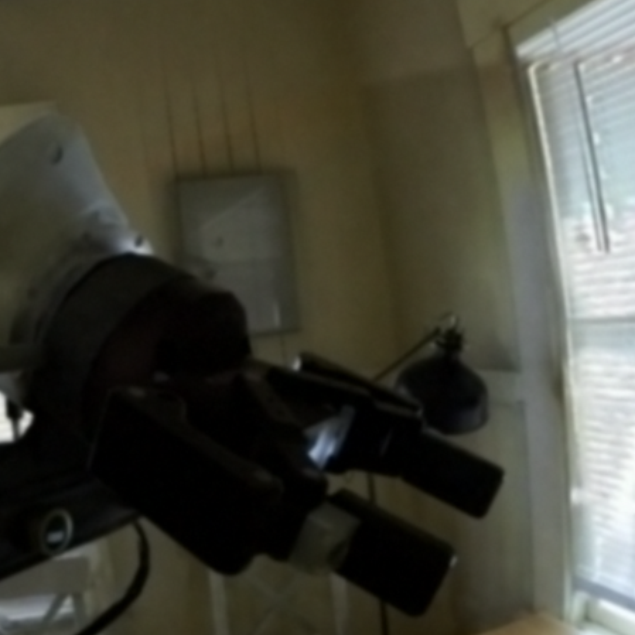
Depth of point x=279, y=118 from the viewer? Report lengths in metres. roughly 1.97 metres
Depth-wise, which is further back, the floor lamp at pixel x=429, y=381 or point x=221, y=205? point x=221, y=205
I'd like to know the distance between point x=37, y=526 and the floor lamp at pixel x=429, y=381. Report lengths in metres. roughly 1.08 metres
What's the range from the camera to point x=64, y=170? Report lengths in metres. roughly 0.23 metres
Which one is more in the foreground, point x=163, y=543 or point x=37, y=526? point x=37, y=526
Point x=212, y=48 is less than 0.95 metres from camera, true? no
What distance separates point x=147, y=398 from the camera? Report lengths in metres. roughly 0.19 metres
